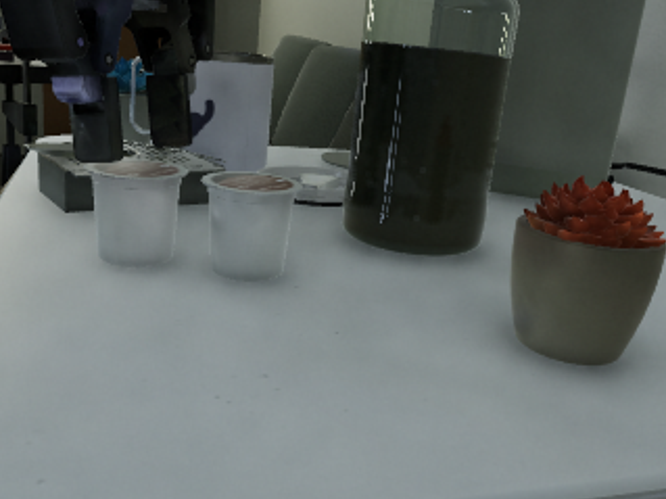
Find the depth of the dark jar at (422, 101). Answer: 37.9 cm
How far back from the lens is the surface at (143, 230)? Answer: 33.6 cm
The coffee pod at (143, 214) is how far from the camera? Answer: 33.3 cm
